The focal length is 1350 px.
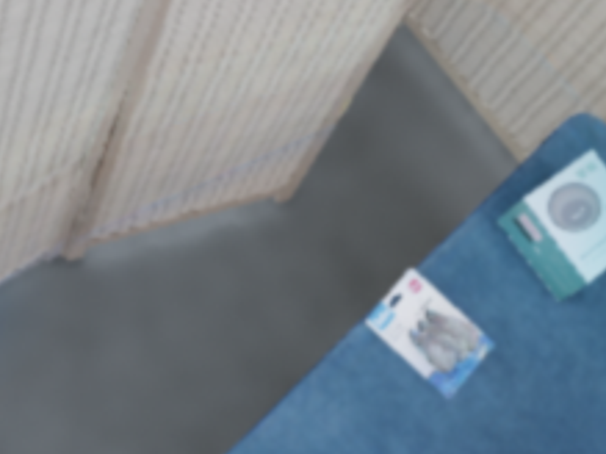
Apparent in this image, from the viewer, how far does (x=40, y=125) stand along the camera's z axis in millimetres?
1954

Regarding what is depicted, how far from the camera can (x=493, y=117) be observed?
305.7 cm

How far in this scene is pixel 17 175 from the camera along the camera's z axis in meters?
2.097

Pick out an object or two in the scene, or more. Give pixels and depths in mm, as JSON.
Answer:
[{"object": "blister pack", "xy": [438, 344], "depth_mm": 2027}, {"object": "teal product box", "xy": [574, 214], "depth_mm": 2096}]

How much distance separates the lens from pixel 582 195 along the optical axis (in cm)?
211.4

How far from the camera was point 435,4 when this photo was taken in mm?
3001

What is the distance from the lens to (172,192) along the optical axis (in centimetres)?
259.5
